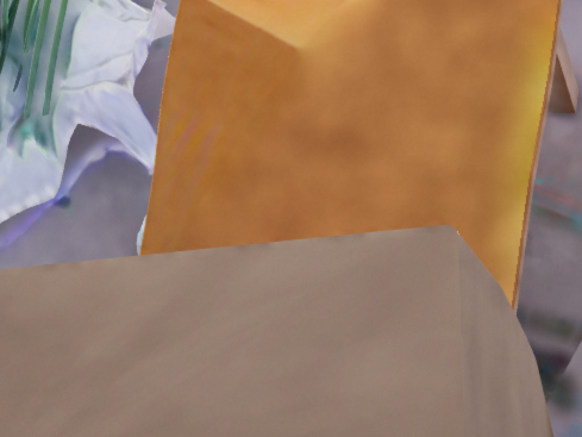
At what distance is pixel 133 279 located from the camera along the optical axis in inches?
64.72

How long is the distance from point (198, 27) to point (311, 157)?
0.26 metres

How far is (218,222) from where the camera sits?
7.083ft

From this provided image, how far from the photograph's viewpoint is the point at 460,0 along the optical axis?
2185 mm

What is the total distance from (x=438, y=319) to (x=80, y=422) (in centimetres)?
34.5

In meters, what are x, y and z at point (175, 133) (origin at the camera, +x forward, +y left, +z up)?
(2.223, 0.148, 0.108)

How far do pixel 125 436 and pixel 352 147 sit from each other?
0.67 m

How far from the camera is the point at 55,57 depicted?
264.4 centimetres

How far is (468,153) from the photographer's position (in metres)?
2.10

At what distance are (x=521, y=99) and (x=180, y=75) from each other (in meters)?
0.45

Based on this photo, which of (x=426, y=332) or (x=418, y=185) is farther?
(x=418, y=185)

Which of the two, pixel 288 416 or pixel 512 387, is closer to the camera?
pixel 288 416

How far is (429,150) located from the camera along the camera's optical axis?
6.945 ft

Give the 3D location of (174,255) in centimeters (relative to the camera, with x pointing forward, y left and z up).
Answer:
(164.2, 11.0, -3.5)

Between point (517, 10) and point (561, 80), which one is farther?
point (561, 80)

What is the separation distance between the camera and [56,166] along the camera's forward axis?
2588mm

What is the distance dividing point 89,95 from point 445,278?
114.2 cm

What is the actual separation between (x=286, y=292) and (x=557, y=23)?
70.5 centimetres

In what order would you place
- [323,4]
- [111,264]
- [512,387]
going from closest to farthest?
[111,264]
[512,387]
[323,4]

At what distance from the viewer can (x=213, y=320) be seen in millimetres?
1604

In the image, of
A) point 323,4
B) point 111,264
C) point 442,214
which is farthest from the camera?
point 323,4

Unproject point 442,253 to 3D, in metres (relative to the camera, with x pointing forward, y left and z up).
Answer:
(1.567, -0.136, -0.031)

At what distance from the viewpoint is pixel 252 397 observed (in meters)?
1.56
